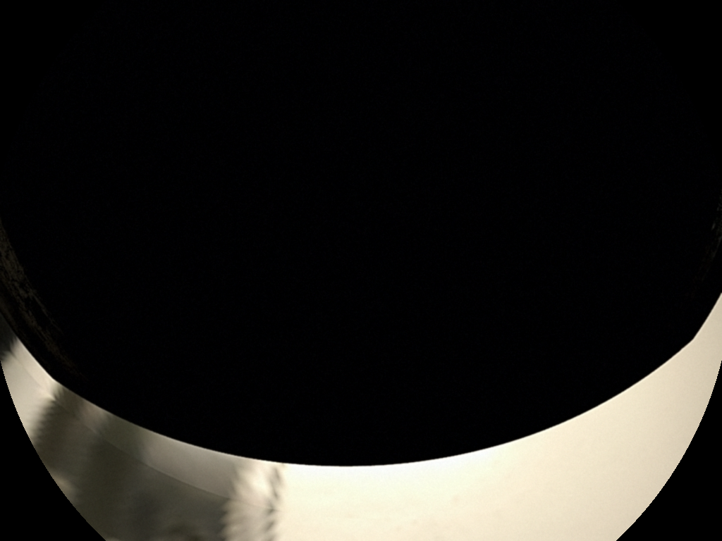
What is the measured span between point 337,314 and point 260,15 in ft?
1.323

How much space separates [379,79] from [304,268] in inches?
9.61

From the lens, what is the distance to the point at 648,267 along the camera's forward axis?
1.043ft

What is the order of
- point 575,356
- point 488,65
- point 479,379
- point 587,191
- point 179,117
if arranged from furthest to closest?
point 479,379 → point 575,356 → point 587,191 → point 179,117 → point 488,65

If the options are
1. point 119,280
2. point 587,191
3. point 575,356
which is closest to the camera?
point 587,191

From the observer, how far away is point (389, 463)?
0.940 meters

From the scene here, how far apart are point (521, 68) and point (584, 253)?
303 millimetres

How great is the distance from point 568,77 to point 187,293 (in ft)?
2.084

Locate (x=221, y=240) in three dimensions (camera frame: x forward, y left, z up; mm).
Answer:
(308, 187, 40)

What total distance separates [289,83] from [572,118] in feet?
1.091

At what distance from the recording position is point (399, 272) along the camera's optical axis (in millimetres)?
334

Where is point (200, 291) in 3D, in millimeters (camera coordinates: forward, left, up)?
(360, 261, -34)

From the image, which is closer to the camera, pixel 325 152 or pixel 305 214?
pixel 325 152

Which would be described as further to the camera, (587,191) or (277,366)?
(277,366)

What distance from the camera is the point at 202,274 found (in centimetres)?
34.0

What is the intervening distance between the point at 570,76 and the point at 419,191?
0.848 feet

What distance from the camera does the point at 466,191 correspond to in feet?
0.881

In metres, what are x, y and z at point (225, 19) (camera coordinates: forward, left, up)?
(0.150, 0.144, 0.268)

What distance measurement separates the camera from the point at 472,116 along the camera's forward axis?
21.9 cm

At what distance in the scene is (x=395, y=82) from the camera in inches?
8.05

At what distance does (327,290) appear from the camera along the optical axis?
35.2cm

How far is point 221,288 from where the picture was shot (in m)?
0.355

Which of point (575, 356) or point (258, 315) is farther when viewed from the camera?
point (575, 356)
